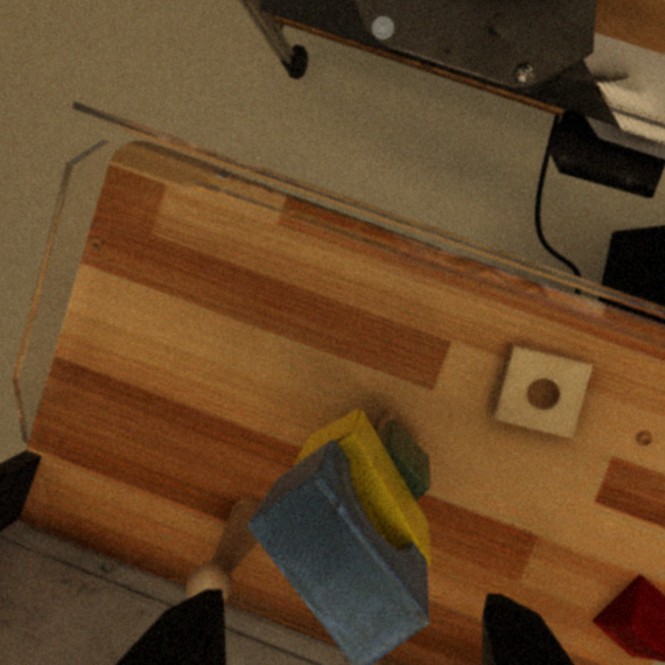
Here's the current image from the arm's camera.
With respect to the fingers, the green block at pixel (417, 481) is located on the right.
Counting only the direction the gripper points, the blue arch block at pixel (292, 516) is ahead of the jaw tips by 0.049m.
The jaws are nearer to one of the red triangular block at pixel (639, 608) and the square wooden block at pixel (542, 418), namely the square wooden block.
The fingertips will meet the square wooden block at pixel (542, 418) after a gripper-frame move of 0.091m to the right, 0.013m down and 0.145m forward.
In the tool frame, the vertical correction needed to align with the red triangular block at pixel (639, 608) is 0.116m down.
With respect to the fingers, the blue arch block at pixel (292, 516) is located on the left.
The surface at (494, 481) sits 0.250m from the camera.
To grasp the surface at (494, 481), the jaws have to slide right.
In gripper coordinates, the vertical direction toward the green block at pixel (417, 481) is down.
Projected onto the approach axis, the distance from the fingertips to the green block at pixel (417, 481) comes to 0.104m.
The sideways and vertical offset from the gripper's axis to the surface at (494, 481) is 0.069m to the right and 0.055m down.
